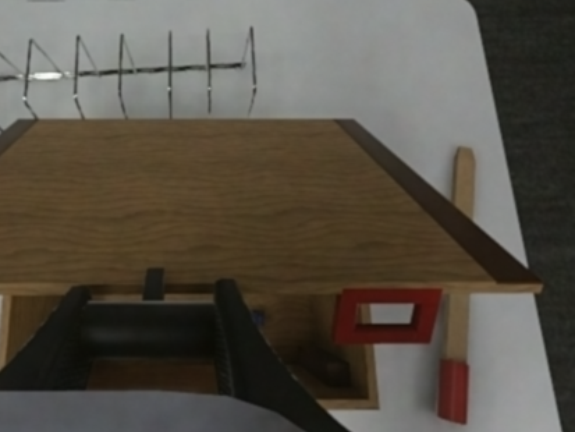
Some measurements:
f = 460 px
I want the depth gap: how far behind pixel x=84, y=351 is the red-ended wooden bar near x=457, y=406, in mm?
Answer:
321 mm
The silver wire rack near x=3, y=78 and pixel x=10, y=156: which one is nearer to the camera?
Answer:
pixel x=10, y=156
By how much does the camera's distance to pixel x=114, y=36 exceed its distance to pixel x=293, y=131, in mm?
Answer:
143 mm
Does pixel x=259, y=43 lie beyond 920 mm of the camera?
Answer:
no
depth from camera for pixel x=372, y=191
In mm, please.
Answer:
231 mm
